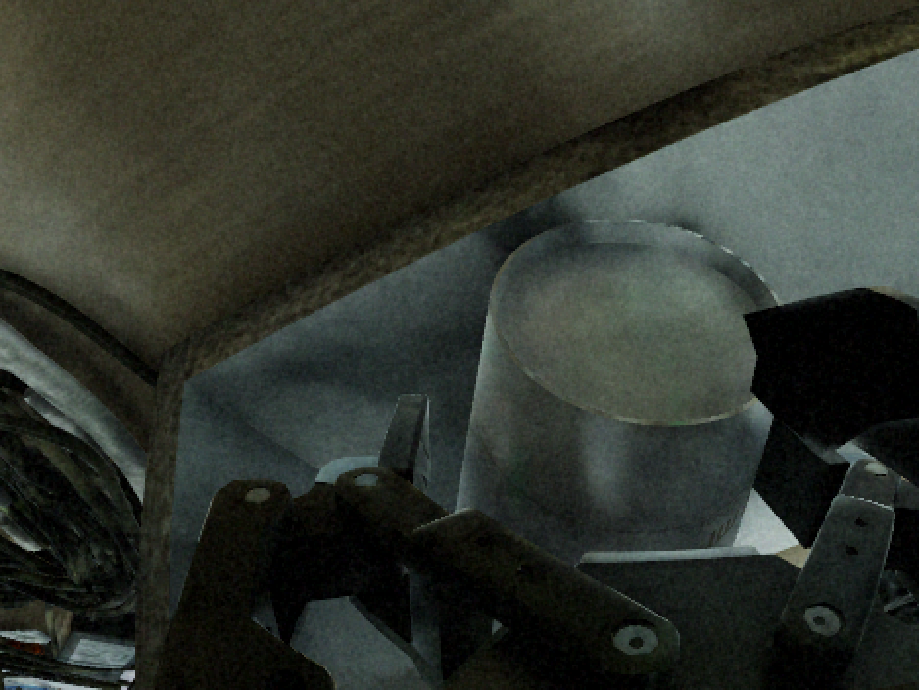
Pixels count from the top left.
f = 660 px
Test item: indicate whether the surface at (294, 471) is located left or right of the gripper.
left
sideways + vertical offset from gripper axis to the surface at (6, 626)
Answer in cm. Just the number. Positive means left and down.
[35.6, 21.6]
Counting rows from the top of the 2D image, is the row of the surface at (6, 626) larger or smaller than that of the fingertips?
larger
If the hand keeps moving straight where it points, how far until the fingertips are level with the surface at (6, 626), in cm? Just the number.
11.0
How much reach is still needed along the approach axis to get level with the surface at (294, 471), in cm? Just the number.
1.5
